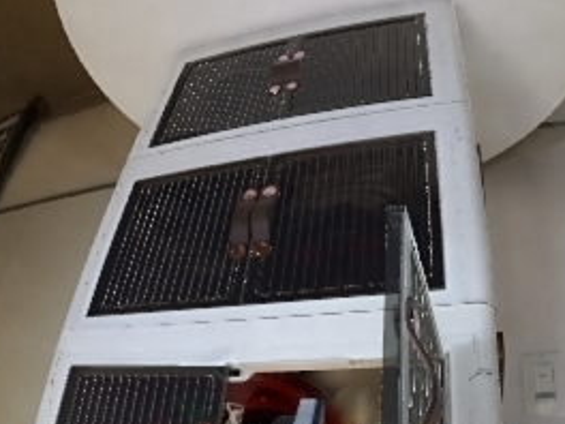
### which one is more distant the spot at pixel (x=5, y=358) or the spot at pixel (x=319, y=138)
1. the spot at pixel (x=5, y=358)
2. the spot at pixel (x=319, y=138)
1.

### which one is more distant the spot at pixel (x=469, y=133) or the spot at pixel (x=48, y=311)
1. the spot at pixel (x=48, y=311)
2. the spot at pixel (x=469, y=133)
1.

### Depth to the spot at pixel (x=480, y=240), please.
1. 243 mm
2. 1654 mm
3. 460 mm
4. 872 mm
3.

